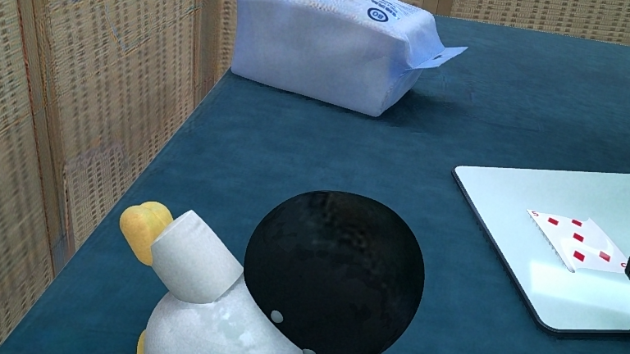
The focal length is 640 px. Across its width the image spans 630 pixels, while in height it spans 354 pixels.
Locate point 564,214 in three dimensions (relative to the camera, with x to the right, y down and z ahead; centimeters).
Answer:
(21.9, 3.3, 56.6)

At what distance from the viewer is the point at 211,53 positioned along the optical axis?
1.411 meters

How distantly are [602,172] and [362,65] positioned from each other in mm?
267

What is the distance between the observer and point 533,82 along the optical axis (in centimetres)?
86.8

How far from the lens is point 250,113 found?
26.95 inches

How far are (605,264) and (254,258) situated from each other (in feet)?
1.089

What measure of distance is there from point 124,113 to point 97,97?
0.096 meters

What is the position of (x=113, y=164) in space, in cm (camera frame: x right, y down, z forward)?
(-37.1, -2.3, 118.7)

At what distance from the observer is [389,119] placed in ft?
2.335

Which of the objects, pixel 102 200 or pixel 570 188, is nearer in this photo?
pixel 570 188

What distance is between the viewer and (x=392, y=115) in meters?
0.720

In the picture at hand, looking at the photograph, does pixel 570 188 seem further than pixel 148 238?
Yes

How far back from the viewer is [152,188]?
0.537 meters

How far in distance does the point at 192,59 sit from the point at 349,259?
1175 millimetres

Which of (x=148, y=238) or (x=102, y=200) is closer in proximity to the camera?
(x=148, y=238)

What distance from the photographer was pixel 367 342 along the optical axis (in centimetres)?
29.3

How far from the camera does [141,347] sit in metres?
0.326
